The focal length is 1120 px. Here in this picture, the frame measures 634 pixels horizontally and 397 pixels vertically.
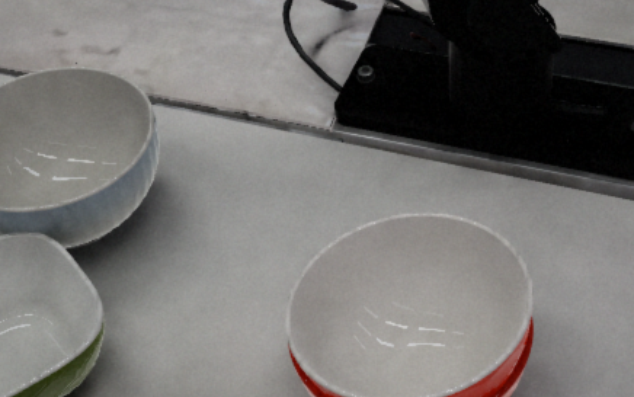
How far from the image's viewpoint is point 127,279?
0.633 m

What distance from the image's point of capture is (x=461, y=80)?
65.1 cm

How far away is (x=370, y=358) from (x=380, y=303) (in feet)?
0.095

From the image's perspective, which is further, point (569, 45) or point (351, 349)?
point (569, 45)

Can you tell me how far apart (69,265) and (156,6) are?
0.279m

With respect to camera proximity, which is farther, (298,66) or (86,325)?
(298,66)

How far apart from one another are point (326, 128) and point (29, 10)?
25.8cm

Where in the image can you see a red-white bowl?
(431, 323)

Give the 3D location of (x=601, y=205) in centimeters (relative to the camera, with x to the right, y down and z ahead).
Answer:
(16.4, 0.4, 63.8)

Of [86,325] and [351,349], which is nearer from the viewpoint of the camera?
[351,349]

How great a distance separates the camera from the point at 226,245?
25.37 inches

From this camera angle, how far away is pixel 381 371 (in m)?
0.541

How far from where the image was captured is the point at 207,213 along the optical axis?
26.14 inches

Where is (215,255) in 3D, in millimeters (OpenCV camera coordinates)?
(-57, 32, 640)

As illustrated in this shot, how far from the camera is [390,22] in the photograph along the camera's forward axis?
772 mm

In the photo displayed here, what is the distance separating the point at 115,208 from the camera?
608 mm

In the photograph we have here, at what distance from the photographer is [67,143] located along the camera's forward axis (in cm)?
68.6

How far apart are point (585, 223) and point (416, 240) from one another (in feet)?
0.428
